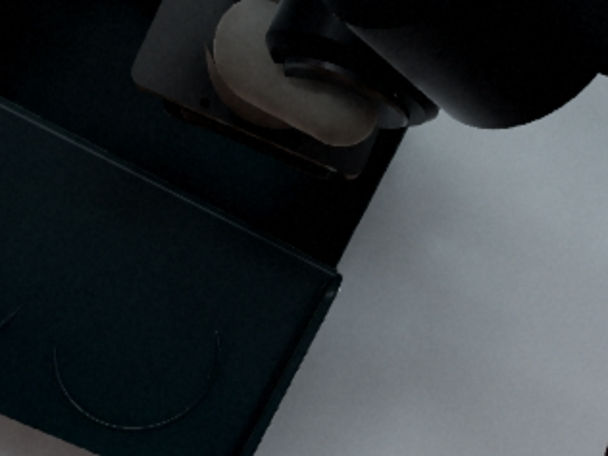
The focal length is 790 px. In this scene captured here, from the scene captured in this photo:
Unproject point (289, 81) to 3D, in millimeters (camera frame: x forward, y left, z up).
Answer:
(256, 3, 45)

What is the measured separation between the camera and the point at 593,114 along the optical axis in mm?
533

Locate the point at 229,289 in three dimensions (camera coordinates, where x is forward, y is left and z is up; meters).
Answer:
(0.432, 0.037, -0.033)

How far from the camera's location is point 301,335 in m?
0.430

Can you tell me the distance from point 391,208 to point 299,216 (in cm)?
6.0

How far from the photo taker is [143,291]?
429mm

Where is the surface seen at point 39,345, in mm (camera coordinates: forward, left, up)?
(423, 126, -58)

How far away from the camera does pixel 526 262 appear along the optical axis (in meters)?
0.521

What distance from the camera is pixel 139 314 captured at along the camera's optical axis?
0.428 m

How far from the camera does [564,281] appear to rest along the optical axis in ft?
1.713

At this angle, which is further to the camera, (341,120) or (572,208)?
(572,208)

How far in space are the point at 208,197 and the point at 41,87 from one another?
0.360ft

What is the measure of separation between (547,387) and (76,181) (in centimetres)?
31.6

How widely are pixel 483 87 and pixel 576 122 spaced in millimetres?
372

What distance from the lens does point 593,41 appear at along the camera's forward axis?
0.614 feet

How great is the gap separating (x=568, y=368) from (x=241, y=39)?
13.77 inches

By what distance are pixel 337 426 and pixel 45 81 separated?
266mm

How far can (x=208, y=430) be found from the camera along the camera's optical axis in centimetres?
42.6

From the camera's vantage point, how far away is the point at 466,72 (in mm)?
186
